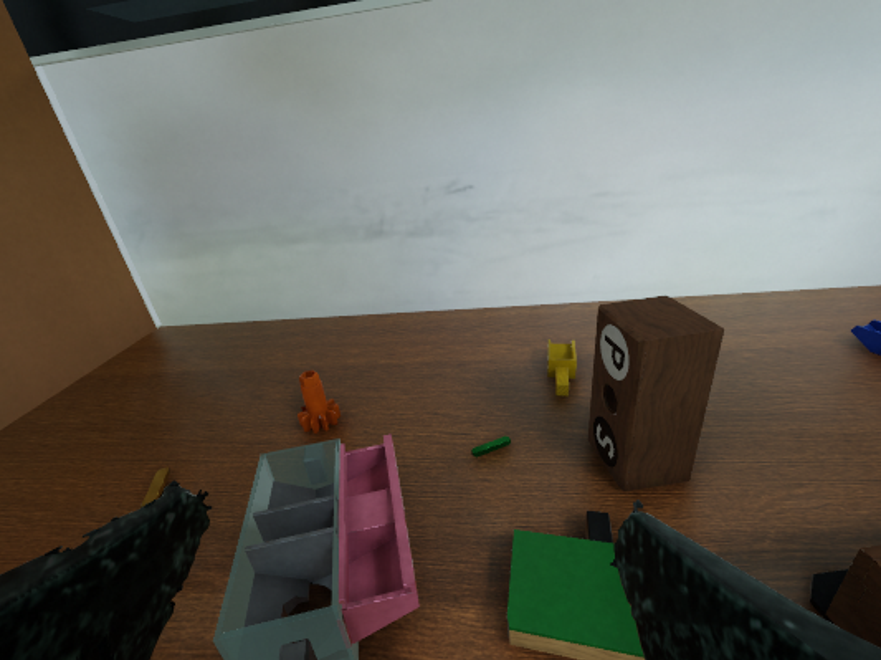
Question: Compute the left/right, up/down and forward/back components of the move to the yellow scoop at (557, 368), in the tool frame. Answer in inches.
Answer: The TCP reaches the yellow scoop at (557, 368) after a tool-frame translation of 5.3 inches to the right, 4.7 inches down and 12.7 inches forward.

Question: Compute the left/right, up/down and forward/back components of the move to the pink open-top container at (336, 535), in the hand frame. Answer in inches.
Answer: The move that takes the tool tip to the pink open-top container, in its own frame, is 1.9 inches to the left, 4.7 inches down and 4.2 inches forward.

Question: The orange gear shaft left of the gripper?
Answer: yep

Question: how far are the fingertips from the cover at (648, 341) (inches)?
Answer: Straight-line range from the fingertips to the cover: 8.4 inches.

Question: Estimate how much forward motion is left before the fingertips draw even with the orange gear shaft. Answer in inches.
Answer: The orange gear shaft lies ahead of the gripper tips, along the gripper axis, by 11.0 inches.

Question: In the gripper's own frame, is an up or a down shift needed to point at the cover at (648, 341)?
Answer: In the gripper's frame, pointing straight at the cover at (648, 341) requires the gripper to move down.

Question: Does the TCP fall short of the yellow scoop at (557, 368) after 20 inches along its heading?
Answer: nope

